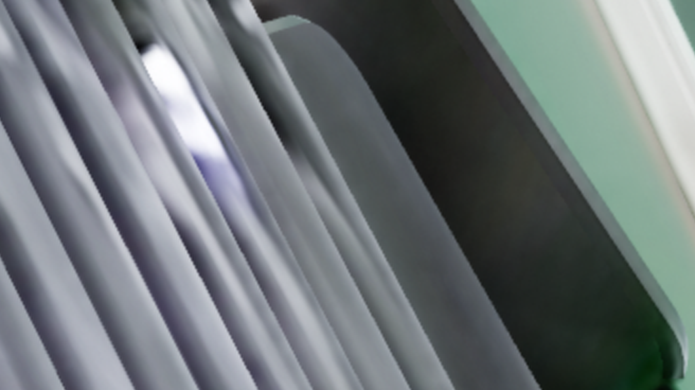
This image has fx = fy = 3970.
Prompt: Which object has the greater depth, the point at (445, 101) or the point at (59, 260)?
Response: the point at (445, 101)

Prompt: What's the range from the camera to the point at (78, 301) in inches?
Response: 13.2 inches

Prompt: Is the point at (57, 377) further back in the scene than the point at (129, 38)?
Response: no

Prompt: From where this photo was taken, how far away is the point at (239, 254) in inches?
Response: 14.9 inches

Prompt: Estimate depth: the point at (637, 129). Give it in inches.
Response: 36.6 inches

